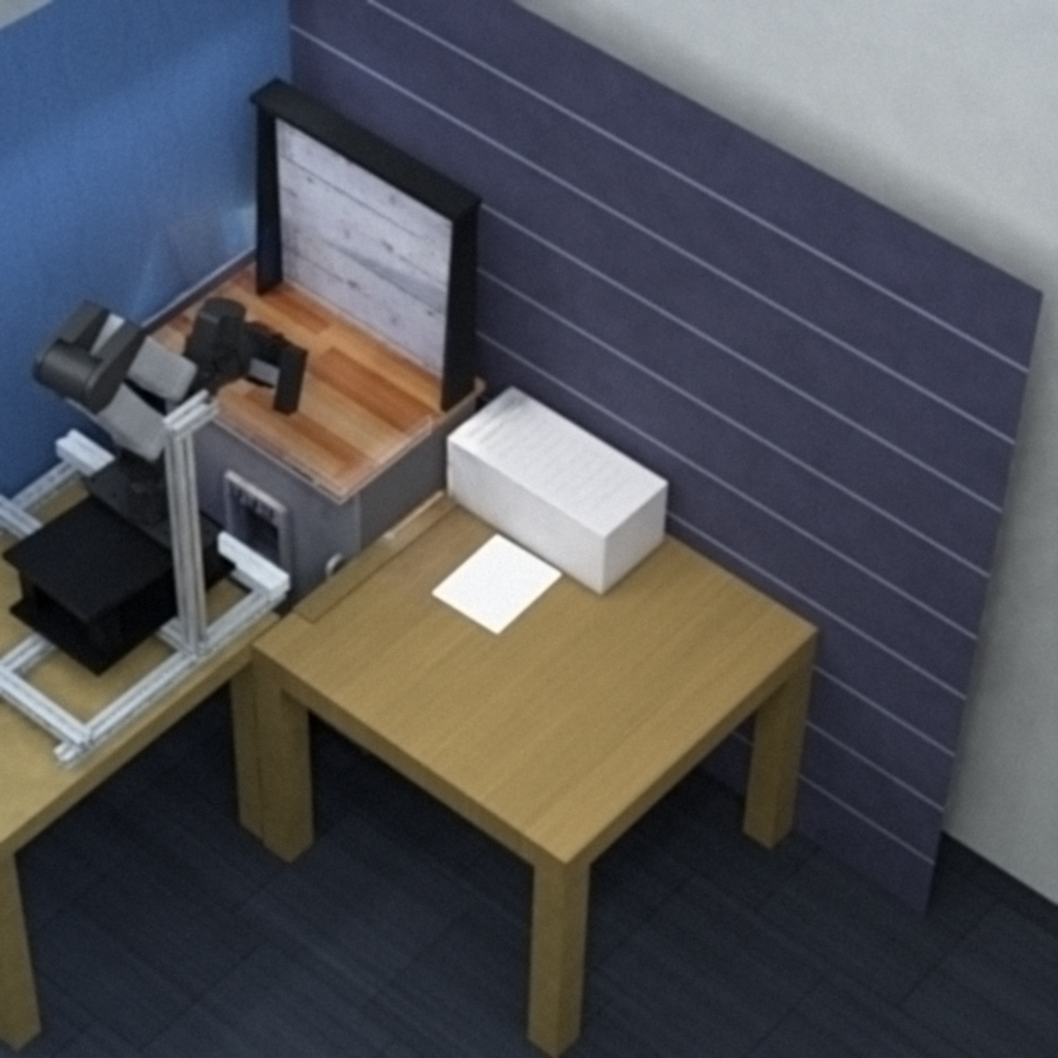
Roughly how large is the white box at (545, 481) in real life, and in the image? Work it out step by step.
Real size ~ 31.6 cm
Opposite edges: (460, 427), (652, 550)
Apparent size = sqrt((652 - 460)**2 + (550 - 427)**2) = 228 px
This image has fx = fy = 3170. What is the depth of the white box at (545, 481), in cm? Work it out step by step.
Distance from the camera = focal length * real size / apparent size = 3170 * 31.6 / 228 = 439.4 cm
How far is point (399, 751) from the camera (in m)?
4.167
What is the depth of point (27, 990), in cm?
428.7
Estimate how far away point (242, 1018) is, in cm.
439.5
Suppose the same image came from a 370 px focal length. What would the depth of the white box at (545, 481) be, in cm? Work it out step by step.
Distance from the camera = focal length * real size / apparent size = 370 * 31.6 / 228 = 51.3 cm
